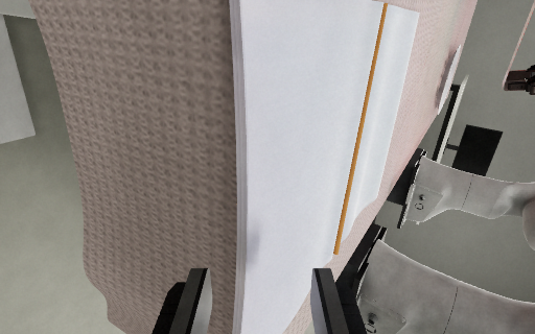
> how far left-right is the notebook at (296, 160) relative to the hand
Right by 1.7 centimetres
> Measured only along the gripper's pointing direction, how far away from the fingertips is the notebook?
5.1 centimetres
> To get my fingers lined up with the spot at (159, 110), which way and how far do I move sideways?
Left by 5.6 centimetres
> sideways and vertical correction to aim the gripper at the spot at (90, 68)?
Left by 10.3 centimetres; up by 7.2 centimetres
